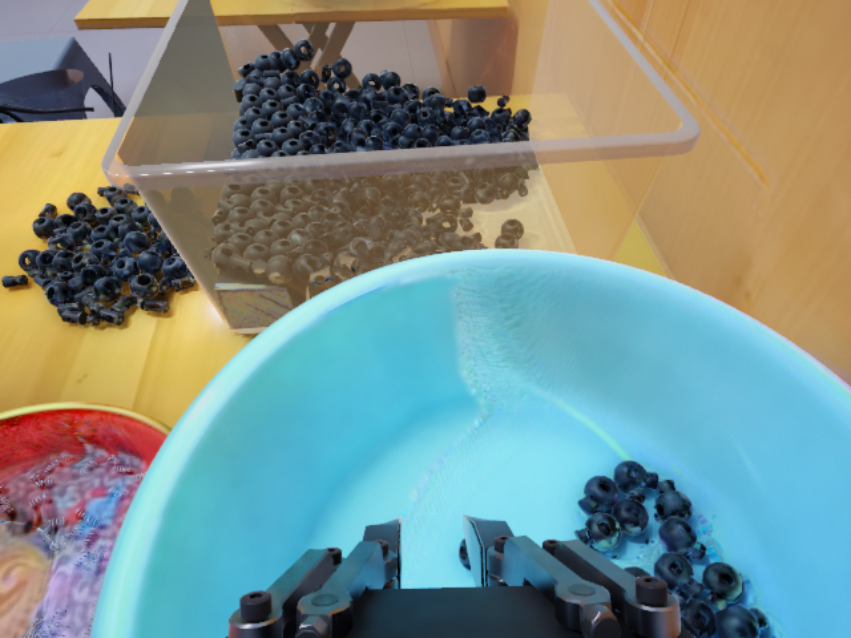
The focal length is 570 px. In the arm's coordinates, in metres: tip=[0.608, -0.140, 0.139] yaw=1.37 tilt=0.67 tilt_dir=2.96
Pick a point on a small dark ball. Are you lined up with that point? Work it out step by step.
Small dark ball: pixel (676, 538)
Spot straight below the gripper: (431, 580)
Error right in the image ≈ 0.119 m
Error up in the image ≈ 0.010 m
Image right, in the arm's axes = (cos(yaw), sin(yaw)) = (cos(1.37), sin(1.37)) = (0.199, 0.980)
Image up, in the arm's axes = (-sin(yaw), cos(yaw)) = (-0.980, 0.199)
Move = error right × image right + error up × image up = 0.119 × (0.199, 0.980) + 0.010 × (-0.980, 0.199) = (0.014, 0.119) m
Goal = tip + move = (0.608, -0.140) + (0.014, 0.119) = (0.622, -0.021) m
Distance to move = √(0.014² + 0.119²) = 0.120 m
Lined up (within 0.02 m)? 0.120 ≥ 0.02, so no
